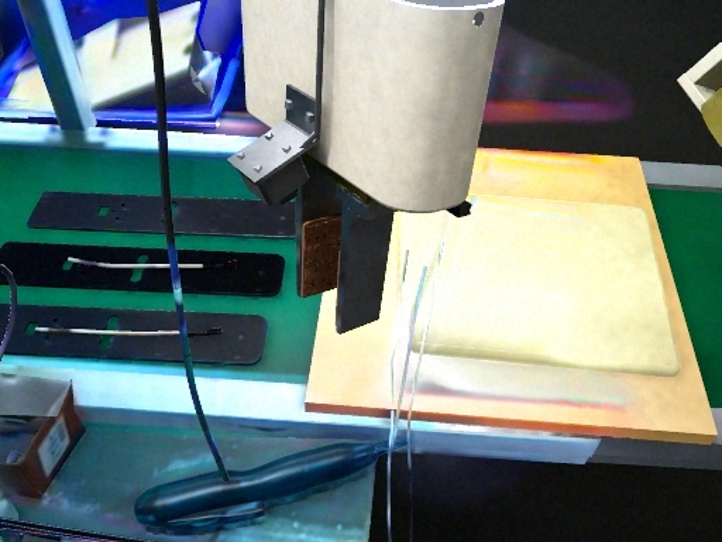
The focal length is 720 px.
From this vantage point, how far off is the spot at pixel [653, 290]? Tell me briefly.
Looking through the camera, the spot at pixel [653, 290] is about 84.3 centimetres away.
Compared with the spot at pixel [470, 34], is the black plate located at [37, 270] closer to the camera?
no
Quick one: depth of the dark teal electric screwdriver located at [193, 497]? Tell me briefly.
The camera is separated from the dark teal electric screwdriver located at [193, 497] by 69.8 centimetres.
